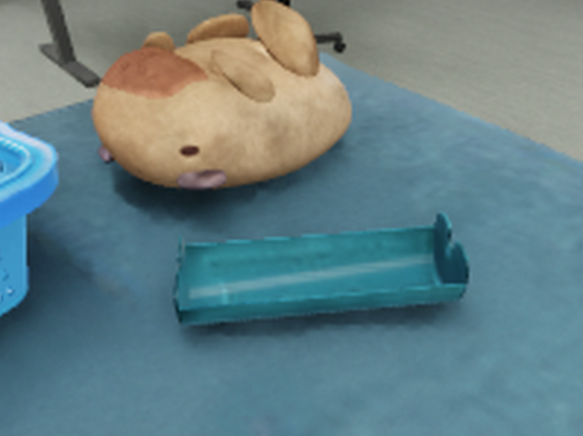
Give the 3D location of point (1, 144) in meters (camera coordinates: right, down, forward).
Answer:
(-0.163, -0.040, 0.314)

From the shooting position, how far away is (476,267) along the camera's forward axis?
1.209 feet

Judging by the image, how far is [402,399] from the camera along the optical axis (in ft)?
0.932

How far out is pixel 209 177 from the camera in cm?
38.4

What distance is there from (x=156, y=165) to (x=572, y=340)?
292 mm

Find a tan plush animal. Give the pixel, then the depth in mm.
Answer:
(209, 109), 385 mm

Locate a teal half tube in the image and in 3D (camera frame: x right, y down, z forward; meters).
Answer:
(379, 279), at (0.060, 0.042, 0.355)

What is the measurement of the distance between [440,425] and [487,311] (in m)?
0.093

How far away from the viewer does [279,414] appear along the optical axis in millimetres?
279

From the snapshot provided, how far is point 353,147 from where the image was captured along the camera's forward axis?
507 mm

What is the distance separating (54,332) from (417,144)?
0.348m

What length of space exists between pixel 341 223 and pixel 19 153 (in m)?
0.221

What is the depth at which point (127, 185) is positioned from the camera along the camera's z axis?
0.462m

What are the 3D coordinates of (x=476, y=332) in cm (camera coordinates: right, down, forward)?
(11.4, 7.0, 32.1)

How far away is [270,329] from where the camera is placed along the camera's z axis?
1.075 feet

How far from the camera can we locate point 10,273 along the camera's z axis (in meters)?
0.321
